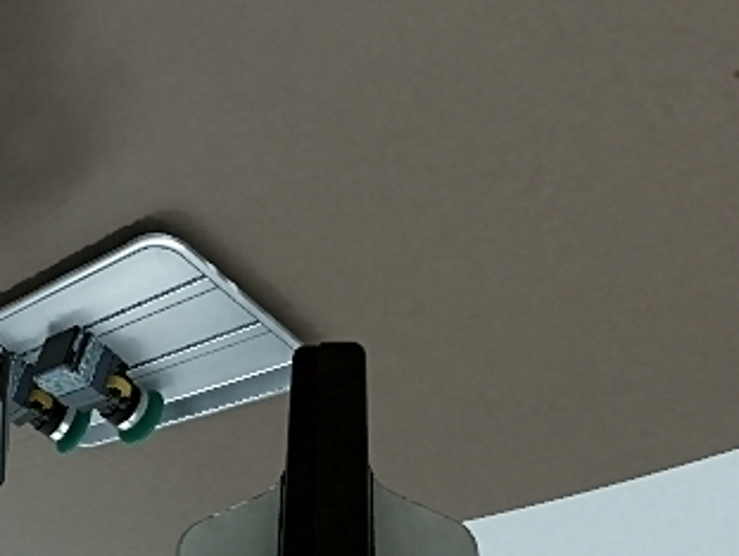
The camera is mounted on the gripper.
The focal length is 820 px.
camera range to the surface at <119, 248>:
38.8 cm
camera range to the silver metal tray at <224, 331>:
45.5 cm
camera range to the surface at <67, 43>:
30.8 cm
